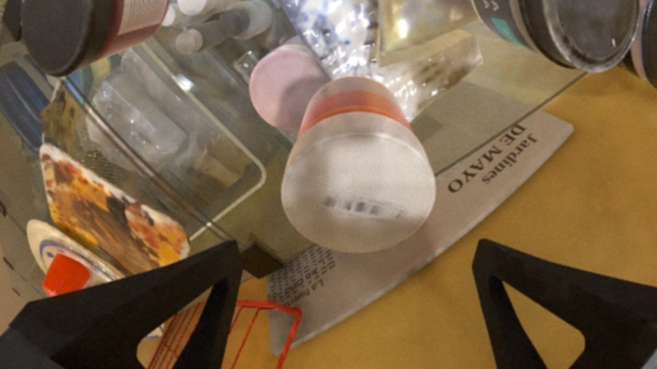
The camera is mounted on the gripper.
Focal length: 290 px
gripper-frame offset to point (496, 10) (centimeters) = right by 6.9, then up by 9.6, then forward by 5.5
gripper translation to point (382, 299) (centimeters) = right by 2.0, then down by 9.1, then forward by 6.2
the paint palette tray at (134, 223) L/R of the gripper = left
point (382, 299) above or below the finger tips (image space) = below
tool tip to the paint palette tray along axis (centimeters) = 10.9
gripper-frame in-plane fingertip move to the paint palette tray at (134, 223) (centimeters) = left by 21.1, then down by 6.8
